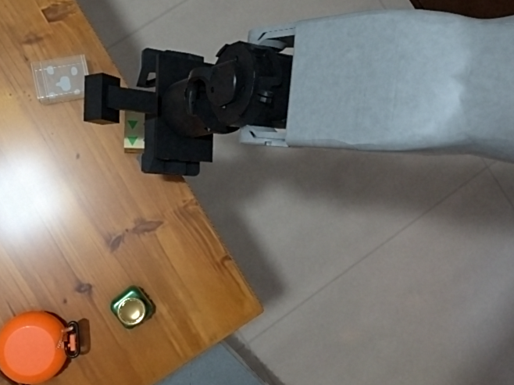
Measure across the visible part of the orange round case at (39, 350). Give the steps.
Physical size ~ 7.9 cm
Edge pixels: (13, 317), (57, 372)
Size in the image = sqrt((57 - 13)**2 + (372 - 317)**2) = 70 px
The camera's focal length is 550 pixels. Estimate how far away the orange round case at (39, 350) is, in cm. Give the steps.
Distance = focal length * physical size / size in the image = 550 * 7.9 / 70 = 62.1 cm
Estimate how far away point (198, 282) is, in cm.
67.1
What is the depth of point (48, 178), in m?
0.652
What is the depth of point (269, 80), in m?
0.409
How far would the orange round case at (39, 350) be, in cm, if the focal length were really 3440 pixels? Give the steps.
Distance = focal length * physical size / size in the image = 3440 * 7.9 / 70 = 388.2 cm
